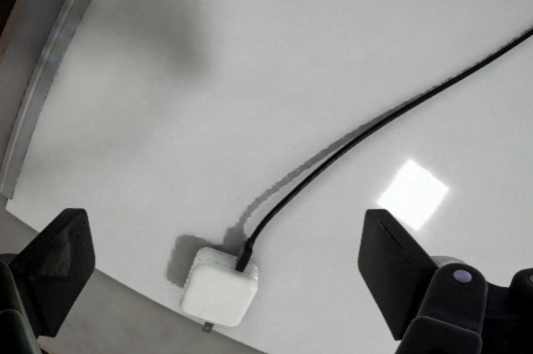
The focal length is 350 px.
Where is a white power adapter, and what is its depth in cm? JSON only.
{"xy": [202, 289], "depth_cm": 22.0}
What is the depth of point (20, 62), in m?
0.219
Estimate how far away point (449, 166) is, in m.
0.215
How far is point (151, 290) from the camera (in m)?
0.256
